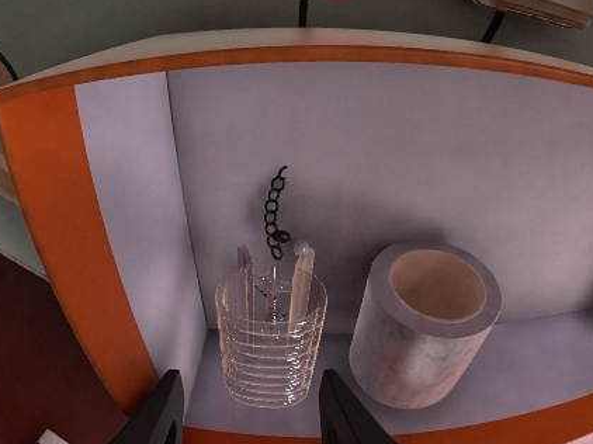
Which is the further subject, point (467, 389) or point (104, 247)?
point (467, 389)

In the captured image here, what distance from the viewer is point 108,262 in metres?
0.068

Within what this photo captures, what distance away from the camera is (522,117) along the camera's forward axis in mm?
101

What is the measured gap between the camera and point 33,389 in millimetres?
416

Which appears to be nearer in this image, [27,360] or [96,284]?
[96,284]

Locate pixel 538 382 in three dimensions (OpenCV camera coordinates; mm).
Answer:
(113, 74, 129)

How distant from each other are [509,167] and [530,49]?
0.041m

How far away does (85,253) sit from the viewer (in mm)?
58

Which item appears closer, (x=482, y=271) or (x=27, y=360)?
(x=482, y=271)

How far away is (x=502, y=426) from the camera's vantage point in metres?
0.115

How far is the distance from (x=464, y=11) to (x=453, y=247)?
0.260 feet

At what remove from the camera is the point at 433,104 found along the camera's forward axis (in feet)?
0.326

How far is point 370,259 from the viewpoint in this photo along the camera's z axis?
133 millimetres

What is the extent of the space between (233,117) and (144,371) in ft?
0.253

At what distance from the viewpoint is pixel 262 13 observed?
8.7 cm

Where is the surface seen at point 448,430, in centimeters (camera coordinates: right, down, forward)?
(6.2, 8.1, 11.7)

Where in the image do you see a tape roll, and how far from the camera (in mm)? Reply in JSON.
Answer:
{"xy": [436, 325], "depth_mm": 94}
